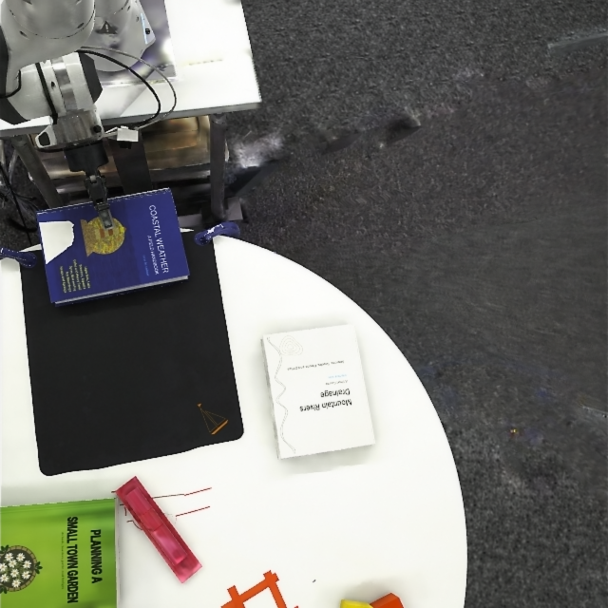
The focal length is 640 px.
How far is the surface at (232, 223) from the black mat seen at (149, 349)?
Somewhere around 30.2cm.
Between the white book seen at (328, 418) and the blue clamp seen at (235, 233), what's the distance?
My estimate is 43.2cm.
Camera-to-blue clamp seen at (235, 233) range?
Close to 133.5cm.
In this picture, how far from the camera is the surface at (232, 223)?
130.0cm, roughly.
Estimate the distance that separates the surface at (66, 366) and the surface at (210, 571).
The distance is about 45.9cm.
Q: distance between the surface at (254, 464) and the surface at (285, 405)?
My estimate is 12.6cm.
What's the camera's distance to the white book seen at (328, 418)?
Around 120.2cm.
If I drew a straight line from the surface at (391, 568) to the surface at (294, 425), how long would it be?
Estimated: 32.2cm.
